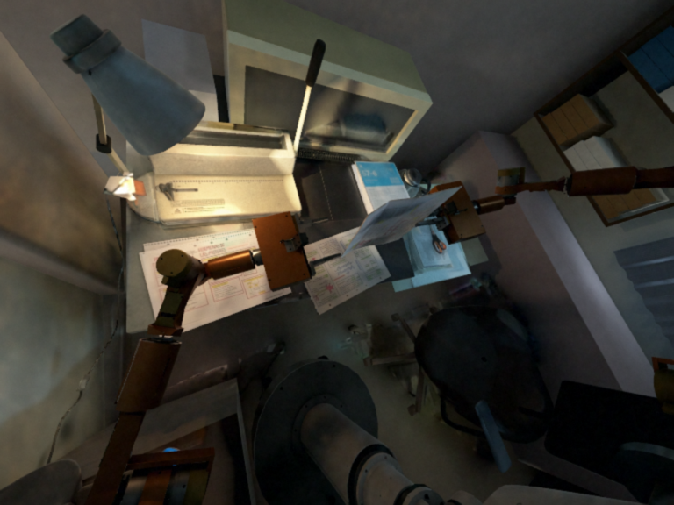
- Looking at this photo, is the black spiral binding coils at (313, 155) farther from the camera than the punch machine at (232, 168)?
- Yes
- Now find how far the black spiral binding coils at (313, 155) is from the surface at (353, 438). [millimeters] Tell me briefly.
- Roughly 939 millimetres.
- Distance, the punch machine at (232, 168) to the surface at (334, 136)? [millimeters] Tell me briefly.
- About 396 millimetres apart.
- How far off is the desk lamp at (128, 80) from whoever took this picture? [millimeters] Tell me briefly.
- 278 millimetres from the camera.
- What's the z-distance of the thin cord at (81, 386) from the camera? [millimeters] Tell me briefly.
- Looks like 597 millimetres.
